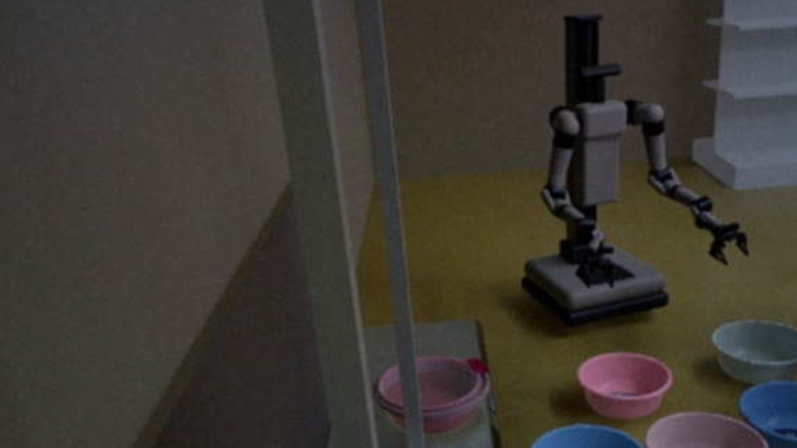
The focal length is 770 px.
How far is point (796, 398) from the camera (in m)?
2.544
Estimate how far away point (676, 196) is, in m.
3.055
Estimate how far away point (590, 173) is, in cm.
312.9
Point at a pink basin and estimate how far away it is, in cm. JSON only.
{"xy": [625, 384], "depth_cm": 283.6}
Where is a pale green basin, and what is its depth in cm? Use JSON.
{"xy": [783, 345], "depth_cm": 292.9}
